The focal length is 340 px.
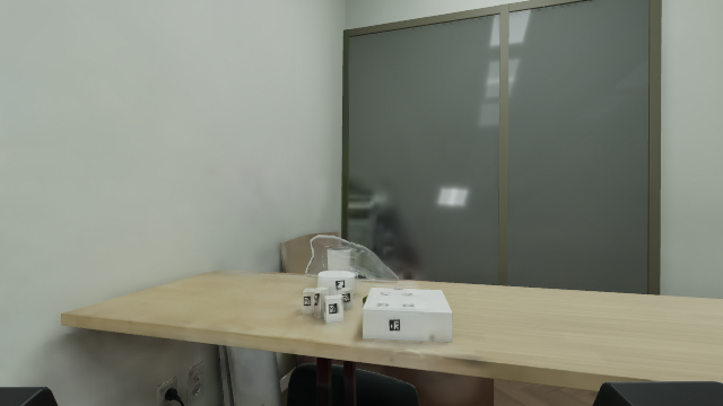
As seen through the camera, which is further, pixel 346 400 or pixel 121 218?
pixel 346 400

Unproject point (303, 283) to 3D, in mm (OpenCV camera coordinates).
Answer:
(-181, 252, 1069)

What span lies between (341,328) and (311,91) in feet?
5.17

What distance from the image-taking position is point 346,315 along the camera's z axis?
2.520ft

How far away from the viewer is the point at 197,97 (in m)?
1.19

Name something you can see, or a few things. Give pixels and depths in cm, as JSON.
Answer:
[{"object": "white box", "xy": [409, 305], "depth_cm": 66.4}, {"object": "white printed block", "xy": [320, 297], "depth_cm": 74.3}]

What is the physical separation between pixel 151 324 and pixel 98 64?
26.64 inches

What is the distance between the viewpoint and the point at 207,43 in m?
1.23

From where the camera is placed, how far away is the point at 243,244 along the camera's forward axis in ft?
4.66

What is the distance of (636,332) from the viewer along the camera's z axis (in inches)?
26.56

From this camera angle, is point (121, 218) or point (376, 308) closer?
point (376, 308)

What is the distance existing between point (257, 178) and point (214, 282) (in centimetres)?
55.3

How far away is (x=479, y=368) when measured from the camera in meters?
0.55

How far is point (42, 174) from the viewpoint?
77.1cm

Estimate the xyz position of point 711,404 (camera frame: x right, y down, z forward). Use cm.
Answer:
(4.6, 2.7, 4.5)

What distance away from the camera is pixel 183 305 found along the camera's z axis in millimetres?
838

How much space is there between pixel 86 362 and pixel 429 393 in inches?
50.65

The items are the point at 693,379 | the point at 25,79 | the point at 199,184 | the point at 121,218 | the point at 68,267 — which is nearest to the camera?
the point at 693,379
